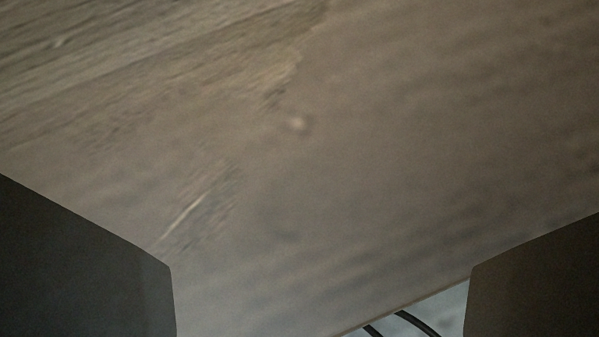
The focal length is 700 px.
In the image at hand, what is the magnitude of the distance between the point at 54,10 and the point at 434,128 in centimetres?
13.0

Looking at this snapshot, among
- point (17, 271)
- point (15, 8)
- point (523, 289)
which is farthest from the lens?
point (15, 8)

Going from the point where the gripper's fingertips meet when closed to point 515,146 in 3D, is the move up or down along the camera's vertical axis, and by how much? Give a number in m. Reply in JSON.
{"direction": "up", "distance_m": 0.024}

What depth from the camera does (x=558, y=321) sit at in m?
0.061

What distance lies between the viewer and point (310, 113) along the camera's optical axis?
0.221 meters

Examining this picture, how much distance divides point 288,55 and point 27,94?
0.277 feet

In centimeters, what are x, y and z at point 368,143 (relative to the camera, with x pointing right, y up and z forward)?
(2.2, 0.8, 21.8)

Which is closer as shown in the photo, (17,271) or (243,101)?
(17,271)

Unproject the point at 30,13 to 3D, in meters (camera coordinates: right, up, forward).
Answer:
(-0.089, 0.051, 0.231)

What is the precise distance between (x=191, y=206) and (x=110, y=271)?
6.01 inches

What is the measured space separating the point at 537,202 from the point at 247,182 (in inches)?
3.49

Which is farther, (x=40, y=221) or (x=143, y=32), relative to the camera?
(x=143, y=32)

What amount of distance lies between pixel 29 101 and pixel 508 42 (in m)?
0.155

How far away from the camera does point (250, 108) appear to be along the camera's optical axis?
0.728ft

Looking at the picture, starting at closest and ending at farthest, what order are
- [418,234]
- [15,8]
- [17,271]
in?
[17,271], [418,234], [15,8]

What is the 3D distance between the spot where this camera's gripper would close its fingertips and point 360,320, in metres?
0.118

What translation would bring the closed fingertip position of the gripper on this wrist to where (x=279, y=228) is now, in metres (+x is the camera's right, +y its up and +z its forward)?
(-0.009, -0.001, 0.121)

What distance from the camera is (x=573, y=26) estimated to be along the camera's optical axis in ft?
0.748

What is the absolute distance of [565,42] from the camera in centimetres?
22.6

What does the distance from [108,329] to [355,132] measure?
163 mm

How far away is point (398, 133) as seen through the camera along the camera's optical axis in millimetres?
219

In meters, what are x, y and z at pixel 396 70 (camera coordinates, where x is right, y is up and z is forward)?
(0.031, 0.031, 0.225)

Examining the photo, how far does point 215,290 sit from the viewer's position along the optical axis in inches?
8.16

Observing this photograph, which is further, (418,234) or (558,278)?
(418,234)

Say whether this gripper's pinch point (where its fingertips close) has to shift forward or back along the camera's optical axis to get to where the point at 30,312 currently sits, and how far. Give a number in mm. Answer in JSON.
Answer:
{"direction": "back", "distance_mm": 45}

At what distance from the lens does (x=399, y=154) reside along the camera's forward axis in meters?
0.217

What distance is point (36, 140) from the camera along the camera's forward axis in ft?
0.722
